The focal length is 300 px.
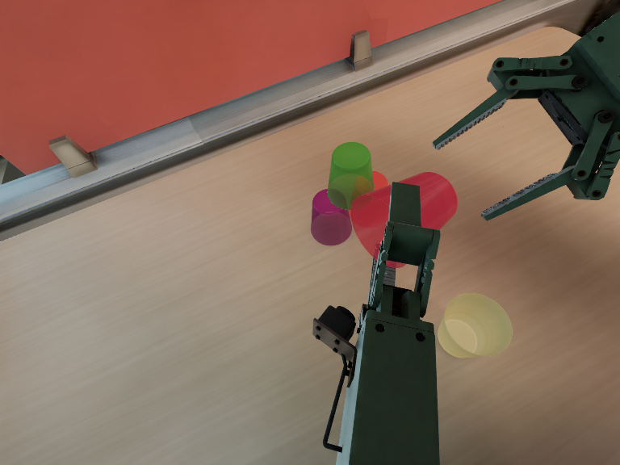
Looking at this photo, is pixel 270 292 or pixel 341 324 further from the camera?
pixel 270 292

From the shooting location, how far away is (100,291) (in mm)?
546

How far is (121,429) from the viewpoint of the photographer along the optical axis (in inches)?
16.73

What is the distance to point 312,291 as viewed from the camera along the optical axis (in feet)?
1.65

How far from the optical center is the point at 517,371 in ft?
1.35

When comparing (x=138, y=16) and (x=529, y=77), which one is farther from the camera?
(x=138, y=16)

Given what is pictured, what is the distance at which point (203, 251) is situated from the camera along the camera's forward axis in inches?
22.40

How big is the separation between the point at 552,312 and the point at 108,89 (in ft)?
2.78

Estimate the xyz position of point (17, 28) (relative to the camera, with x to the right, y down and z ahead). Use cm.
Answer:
(-44.7, -31.1, 45.9)

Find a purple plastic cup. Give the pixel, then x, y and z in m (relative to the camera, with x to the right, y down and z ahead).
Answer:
(328, 224), at (0.030, -0.013, 0.501)

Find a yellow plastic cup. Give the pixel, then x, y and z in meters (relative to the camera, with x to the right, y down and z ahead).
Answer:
(461, 336), at (0.222, 0.152, 0.442)

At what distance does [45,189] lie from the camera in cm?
64.2

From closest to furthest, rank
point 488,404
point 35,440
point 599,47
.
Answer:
point 599,47 < point 488,404 < point 35,440

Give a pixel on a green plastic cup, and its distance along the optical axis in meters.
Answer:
[353,168], 0.418 meters

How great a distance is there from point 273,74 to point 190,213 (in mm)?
368

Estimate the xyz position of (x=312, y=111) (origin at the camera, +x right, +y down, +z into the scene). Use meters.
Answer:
(0.007, -0.308, 0.763)

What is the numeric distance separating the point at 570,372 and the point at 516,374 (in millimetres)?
69

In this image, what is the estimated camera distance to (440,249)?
1.704ft

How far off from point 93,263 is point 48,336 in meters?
0.14

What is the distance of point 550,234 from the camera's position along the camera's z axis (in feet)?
1.68
